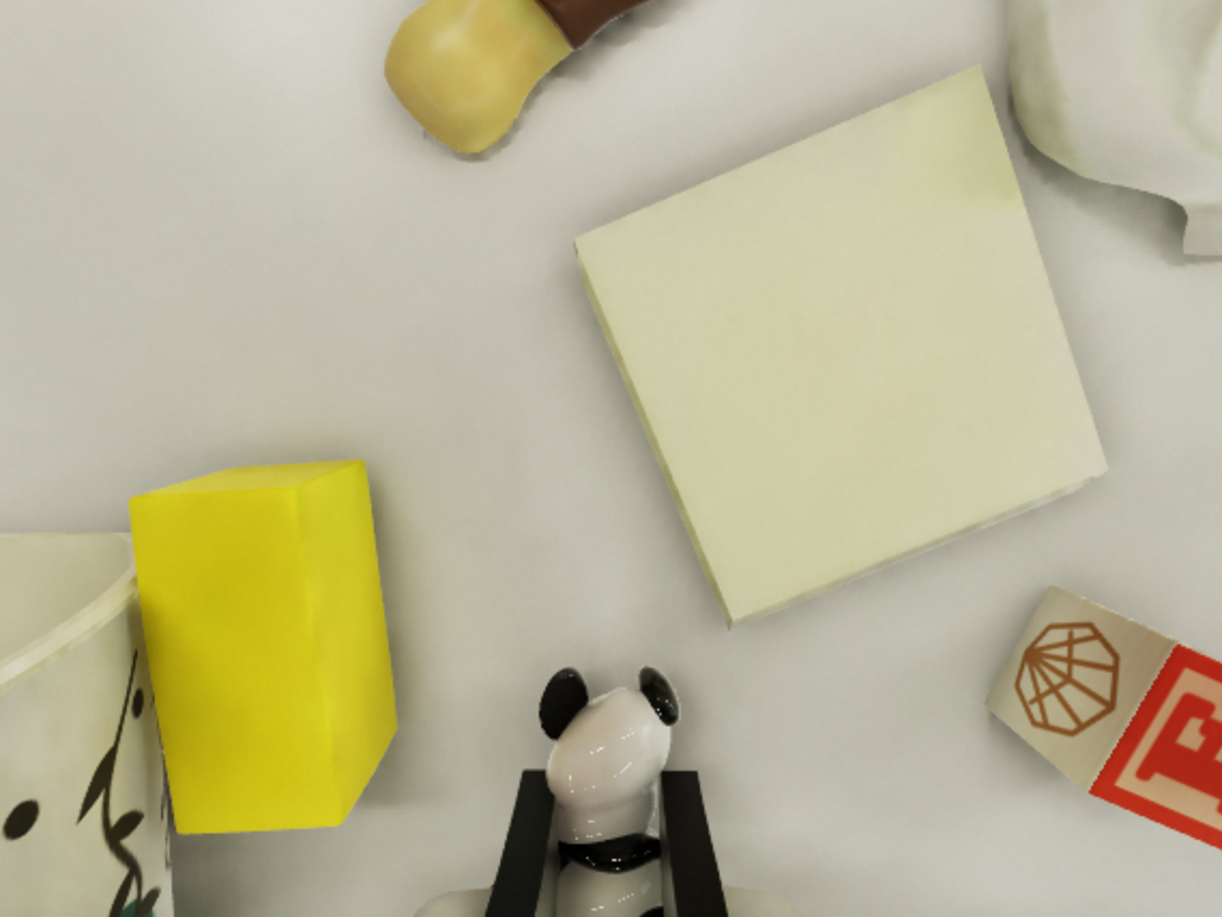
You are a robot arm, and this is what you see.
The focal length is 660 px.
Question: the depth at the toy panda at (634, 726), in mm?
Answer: 116 millimeters.

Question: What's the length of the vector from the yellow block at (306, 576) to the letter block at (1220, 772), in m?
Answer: 0.157 meters.

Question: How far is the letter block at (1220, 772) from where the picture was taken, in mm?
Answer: 111 millimeters.

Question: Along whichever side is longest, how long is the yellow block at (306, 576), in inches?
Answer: 2.5 inches.

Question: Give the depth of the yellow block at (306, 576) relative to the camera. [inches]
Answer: 4.2 inches.

